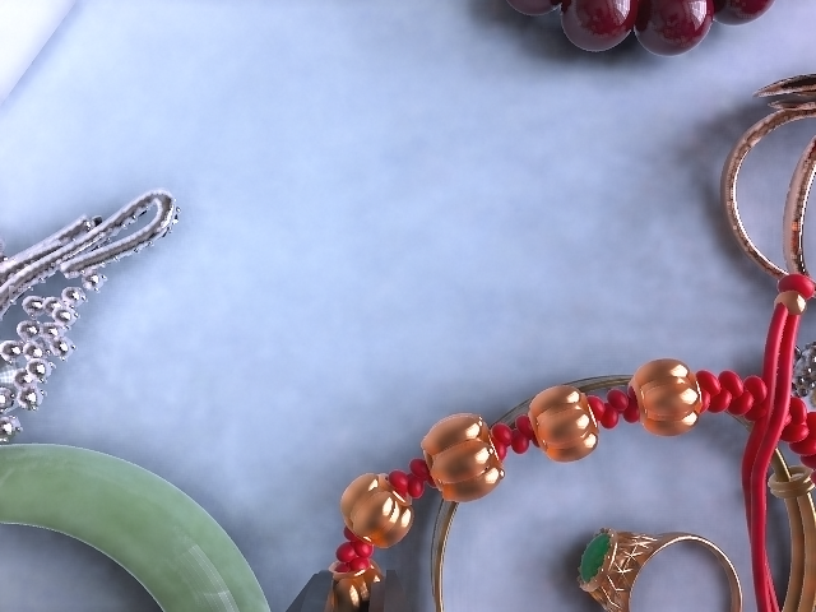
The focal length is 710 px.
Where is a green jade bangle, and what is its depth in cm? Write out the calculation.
Pixel: (152, 537)
Edges: (116, 562), (162, 478)
Span in pixels = √((162 - 116)² + (562 - 478)²) = 96 px
Real span ≈ 1.4 cm
Depth = focal length · real span / span in pixels = 710 · 1.4 / 96 = 10.4 cm
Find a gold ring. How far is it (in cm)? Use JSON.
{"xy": [611, 553], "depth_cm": 11.0}
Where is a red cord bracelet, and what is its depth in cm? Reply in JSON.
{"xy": [648, 403], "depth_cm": 8.5}
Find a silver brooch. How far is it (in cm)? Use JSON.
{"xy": [33, 267], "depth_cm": 11.5}
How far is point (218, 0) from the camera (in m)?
0.127
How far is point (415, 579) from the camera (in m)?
0.119
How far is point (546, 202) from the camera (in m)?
0.123
